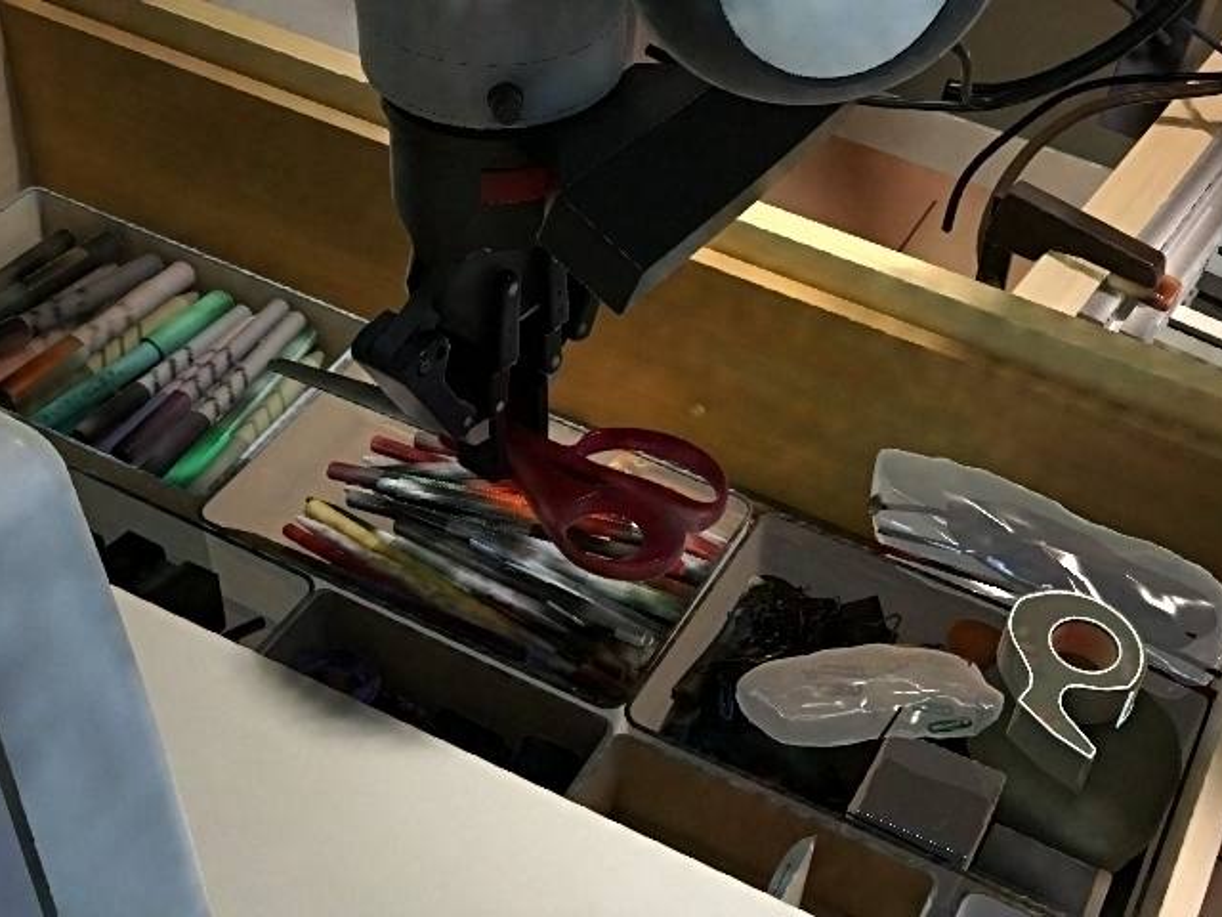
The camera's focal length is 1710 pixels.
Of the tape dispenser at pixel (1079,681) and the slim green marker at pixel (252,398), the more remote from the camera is the slim green marker.
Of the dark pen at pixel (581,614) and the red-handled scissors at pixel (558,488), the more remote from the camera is the dark pen.
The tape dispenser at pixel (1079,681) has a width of 0.06 meters.
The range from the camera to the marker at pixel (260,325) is 0.90 meters.
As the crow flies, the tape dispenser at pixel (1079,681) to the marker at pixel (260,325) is 0.46 meters.
